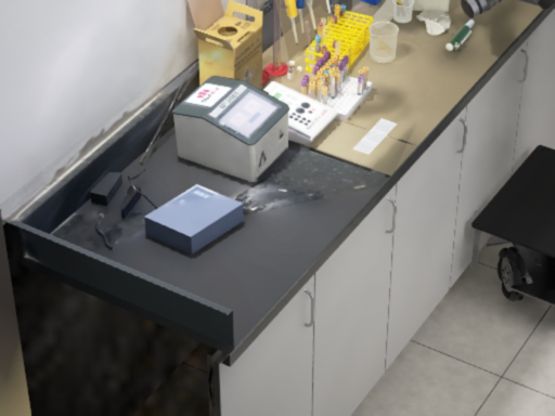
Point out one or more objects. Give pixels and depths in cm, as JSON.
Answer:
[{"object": "large plastic beaker", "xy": [383, 52], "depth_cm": 414.1}, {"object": "blue box", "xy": [188, 213], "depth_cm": 353.3}, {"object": "grey analyser", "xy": [246, 132], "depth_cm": 366.5}]

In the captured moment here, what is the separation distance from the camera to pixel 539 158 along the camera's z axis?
4755mm

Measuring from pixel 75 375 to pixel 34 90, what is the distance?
3.064 ft

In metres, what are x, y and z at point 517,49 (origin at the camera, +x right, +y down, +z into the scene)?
(0.721, -0.477, 4.396)

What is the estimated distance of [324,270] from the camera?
11.929 feet

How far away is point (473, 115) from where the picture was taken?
4239 mm

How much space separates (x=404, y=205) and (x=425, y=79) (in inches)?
14.80

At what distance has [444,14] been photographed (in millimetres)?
4372

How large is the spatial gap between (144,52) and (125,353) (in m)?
0.925

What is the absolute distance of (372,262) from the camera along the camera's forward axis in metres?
3.913

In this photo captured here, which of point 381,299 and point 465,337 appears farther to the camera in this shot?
point 465,337

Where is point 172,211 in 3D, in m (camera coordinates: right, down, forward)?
(-0.253, 0.009, 3.540)

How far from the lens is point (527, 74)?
4563 millimetres

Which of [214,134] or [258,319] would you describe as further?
[214,134]

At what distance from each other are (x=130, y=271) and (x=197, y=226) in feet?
0.888

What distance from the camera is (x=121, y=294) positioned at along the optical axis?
132.53 inches

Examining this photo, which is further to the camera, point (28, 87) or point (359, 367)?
point (359, 367)

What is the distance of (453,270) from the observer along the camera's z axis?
4566mm
